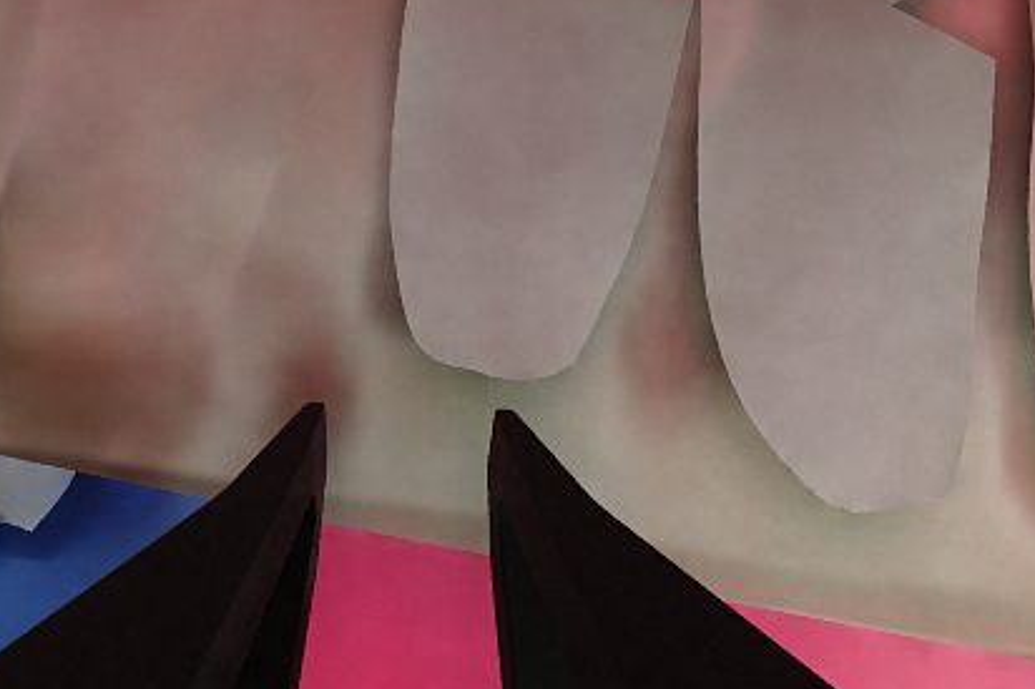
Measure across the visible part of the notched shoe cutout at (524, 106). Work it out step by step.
Actual span ≈ 5.9 cm
Endpoints: (397, 90), (665, 124)
Apparent span = √((665 − 397)² + (124 − 90)²) = 270 px
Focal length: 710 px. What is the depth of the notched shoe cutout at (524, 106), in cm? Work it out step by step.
Distance from the camera = focal length × actual span / apparent span = 710 × 5.9 / 270 = 15.5 cm
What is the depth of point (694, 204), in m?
0.157
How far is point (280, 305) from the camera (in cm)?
15.4
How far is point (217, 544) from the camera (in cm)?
7.1
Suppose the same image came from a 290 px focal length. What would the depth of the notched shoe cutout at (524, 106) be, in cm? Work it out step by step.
Distance from the camera = focal length × actual span / apparent span = 290 × 5.9 / 270 = 6.3 cm
